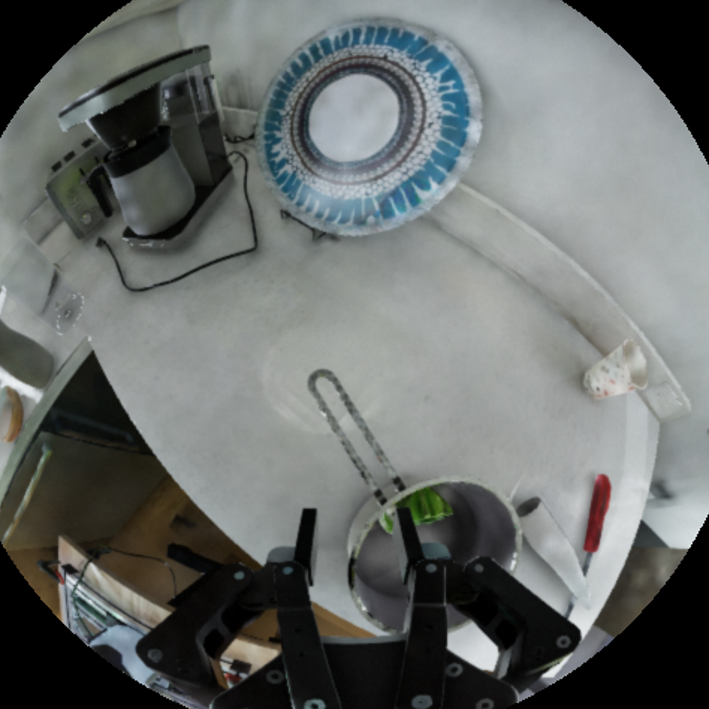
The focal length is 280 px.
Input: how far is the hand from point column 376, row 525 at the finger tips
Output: approx. 19.6cm
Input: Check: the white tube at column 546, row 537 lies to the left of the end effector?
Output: no
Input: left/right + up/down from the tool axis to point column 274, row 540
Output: left 9.2cm, down 16.0cm
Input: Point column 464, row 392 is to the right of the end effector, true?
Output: yes
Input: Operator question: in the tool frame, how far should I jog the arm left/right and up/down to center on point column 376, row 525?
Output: right 2.9cm, down 13.9cm
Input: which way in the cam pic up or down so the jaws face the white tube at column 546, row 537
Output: down
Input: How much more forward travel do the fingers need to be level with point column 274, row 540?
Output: approx. 12.2cm
